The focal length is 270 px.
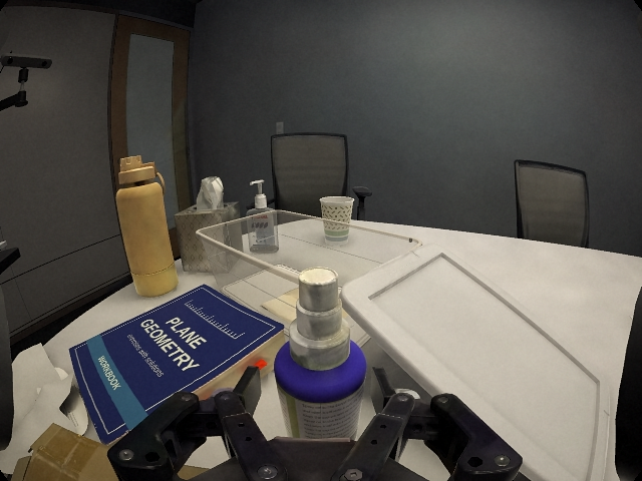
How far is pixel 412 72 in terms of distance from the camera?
150.5 centimetres

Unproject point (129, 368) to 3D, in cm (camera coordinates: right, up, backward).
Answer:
(-20.3, -13.6, -21.6)

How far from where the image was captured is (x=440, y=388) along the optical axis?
163 mm

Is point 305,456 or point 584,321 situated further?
point 584,321

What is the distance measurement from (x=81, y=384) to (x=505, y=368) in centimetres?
42.2

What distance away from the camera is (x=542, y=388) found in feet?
0.562

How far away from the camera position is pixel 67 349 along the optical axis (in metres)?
0.265

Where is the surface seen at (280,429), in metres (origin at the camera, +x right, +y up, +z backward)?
(-0.039, -0.181, -0.215)

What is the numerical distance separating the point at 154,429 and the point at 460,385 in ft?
0.645

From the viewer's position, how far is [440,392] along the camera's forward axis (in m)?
0.161

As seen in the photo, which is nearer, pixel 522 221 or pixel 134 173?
pixel 134 173

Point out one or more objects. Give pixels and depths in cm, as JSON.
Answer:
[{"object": "tissue", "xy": [210, 201], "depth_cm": 53.3}, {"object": "yellow bottle", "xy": [139, 224], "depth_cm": 39.2}]

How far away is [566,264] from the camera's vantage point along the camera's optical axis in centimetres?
52.5

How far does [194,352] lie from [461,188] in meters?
1.801

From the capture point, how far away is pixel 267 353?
0.283m

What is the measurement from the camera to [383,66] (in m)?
1.566

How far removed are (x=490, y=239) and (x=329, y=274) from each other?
0.788 metres

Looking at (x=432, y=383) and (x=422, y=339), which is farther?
(x=422, y=339)
